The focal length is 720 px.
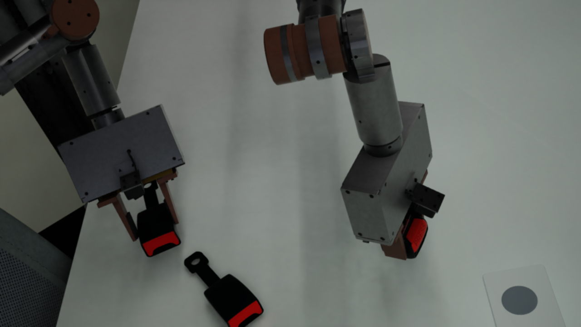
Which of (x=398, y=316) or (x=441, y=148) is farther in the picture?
(x=441, y=148)

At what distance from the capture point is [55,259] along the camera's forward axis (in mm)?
1090

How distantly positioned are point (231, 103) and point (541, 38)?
0.532 m

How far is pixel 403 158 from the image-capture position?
0.779 m

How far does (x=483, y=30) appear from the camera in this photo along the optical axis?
1.239 m

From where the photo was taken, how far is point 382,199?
74.3 cm

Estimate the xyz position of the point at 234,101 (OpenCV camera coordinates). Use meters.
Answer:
(-0.098, -0.108, 1.272)

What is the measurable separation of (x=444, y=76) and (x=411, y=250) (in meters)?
0.418

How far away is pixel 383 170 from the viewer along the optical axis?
0.754 meters

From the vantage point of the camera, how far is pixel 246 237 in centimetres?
103.0

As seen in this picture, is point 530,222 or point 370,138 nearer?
point 370,138

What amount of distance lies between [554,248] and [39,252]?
71.9 centimetres

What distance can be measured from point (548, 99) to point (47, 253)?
0.784 metres

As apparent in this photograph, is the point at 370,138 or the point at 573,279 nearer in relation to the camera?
the point at 370,138

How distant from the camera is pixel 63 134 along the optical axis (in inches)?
58.24

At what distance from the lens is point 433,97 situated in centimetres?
114.6

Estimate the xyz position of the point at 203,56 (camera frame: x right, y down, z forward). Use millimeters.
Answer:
(-169, -208, 1405)
